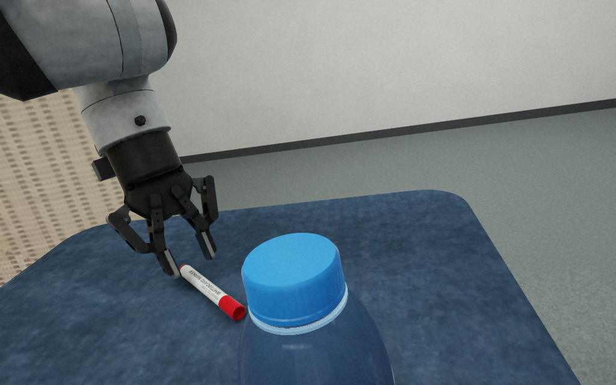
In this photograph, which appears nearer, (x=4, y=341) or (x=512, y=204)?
(x=4, y=341)

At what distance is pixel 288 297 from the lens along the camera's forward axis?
0.415 ft

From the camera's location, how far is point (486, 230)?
6.050ft

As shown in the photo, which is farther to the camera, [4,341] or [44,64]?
[4,341]

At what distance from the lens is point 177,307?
456 millimetres

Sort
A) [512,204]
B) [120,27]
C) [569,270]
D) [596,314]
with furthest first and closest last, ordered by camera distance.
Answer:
[512,204] > [569,270] > [596,314] > [120,27]

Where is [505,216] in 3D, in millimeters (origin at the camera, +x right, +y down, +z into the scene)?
(1009, 124, 1927)

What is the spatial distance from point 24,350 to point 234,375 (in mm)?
267

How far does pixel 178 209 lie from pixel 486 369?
0.37 meters

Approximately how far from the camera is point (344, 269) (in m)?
0.47

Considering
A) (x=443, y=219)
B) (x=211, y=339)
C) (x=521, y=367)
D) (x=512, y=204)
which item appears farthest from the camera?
(x=512, y=204)

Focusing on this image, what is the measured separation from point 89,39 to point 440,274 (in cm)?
42.2

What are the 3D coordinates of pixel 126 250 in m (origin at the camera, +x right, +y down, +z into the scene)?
(-0.299, 0.095, 0.619)

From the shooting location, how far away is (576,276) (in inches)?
57.05

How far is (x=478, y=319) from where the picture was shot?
0.36 metres

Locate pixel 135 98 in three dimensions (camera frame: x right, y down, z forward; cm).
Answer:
(-19.4, -10.5, 42.4)

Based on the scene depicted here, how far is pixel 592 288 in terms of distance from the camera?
1378mm

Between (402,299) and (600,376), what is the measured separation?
1.06m

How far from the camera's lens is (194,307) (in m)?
0.45

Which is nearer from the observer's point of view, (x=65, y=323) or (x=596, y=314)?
(x=65, y=323)

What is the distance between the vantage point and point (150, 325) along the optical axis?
433 millimetres

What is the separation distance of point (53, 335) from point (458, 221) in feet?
1.76

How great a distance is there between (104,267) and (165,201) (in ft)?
0.69
